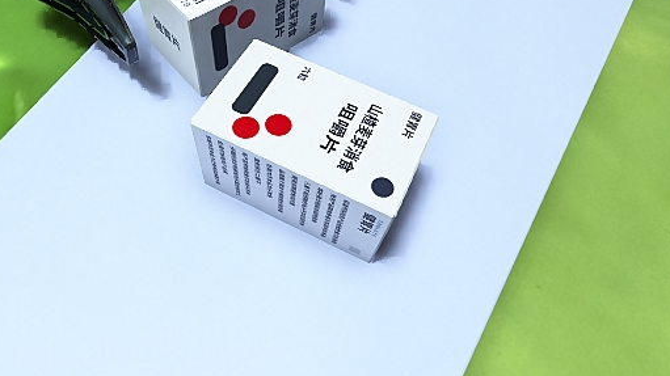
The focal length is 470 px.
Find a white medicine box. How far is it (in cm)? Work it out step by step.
Location: (282, 102)
Opposite edges: (208, 98), (406, 191)
Size in the image = √((406 − 208)² + (191 − 98)²) = 219 px
Actual size ≈ 6.6 cm
Depth = focal length × actual size / size in the image = 470 × 6.6 / 219 = 14.2 cm
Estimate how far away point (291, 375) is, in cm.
14.4
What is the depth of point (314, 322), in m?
0.152
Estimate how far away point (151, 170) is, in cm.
17.5
